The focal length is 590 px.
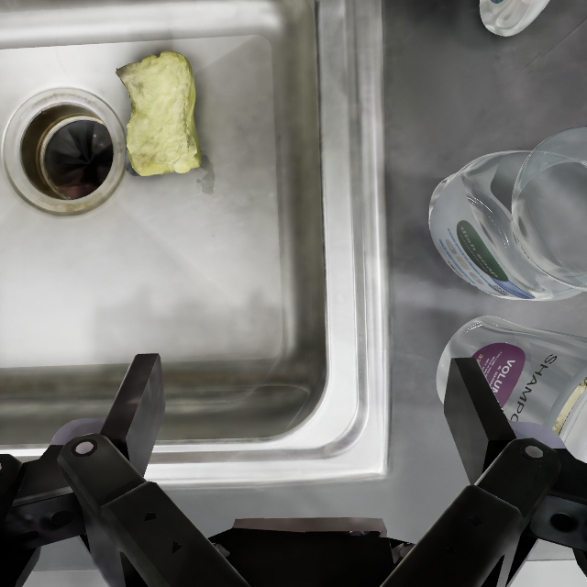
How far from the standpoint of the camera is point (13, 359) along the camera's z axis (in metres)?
0.540

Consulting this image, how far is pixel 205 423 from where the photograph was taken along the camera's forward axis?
45.7cm

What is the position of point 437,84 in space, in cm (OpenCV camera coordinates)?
(9.6, -14.0, 39.5)

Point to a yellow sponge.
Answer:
(160, 152)

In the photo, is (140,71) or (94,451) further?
(140,71)

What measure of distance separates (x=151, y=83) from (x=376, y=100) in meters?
0.218

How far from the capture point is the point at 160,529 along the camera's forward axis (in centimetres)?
10.9

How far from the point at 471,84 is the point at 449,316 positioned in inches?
6.14

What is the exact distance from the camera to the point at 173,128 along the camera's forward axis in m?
0.505

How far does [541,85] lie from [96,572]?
132.8 centimetres

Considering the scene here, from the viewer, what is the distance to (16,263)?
543 millimetres

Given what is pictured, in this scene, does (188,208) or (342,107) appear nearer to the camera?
(342,107)

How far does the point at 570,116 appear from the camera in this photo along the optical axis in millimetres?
392

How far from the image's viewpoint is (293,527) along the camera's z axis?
12.0 centimetres

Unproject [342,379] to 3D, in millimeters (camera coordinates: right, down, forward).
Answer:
(33, 58, 400)

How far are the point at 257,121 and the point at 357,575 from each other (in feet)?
1.526

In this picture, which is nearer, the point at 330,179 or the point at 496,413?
the point at 496,413

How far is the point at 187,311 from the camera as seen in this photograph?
1.752 feet
